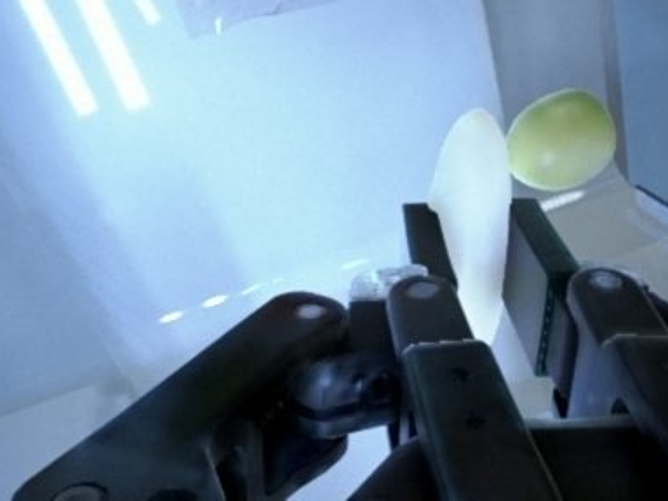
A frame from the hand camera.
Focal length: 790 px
Operator: I'd like to know which is nearer the camera: the spot at (482, 251) or the light green fruit at (581, 136).
Robot: The spot at (482, 251)
Operator: How far away from the viewer does the spot at (434, 347) sit? Answer in cm.
Robot: 10.4 centimetres
Operator: Distance from camera to the spot at (573, 261) minus distance to the spot at (249, 406): what is it? Answer in cm.
Robot: 3.4 centimetres
Operator: The spot at (529, 296) — depth? Answer in cm.
Robot: 14.7 centimetres
Operator: How far from the light green fruit at (581, 136) is the spot at (482, 251)? Answer in cm.
Robot: 15.8 centimetres
Operator: please estimate depth for the spot at (447, 376)
Answer in cm.
Robot: 9.8 centimetres
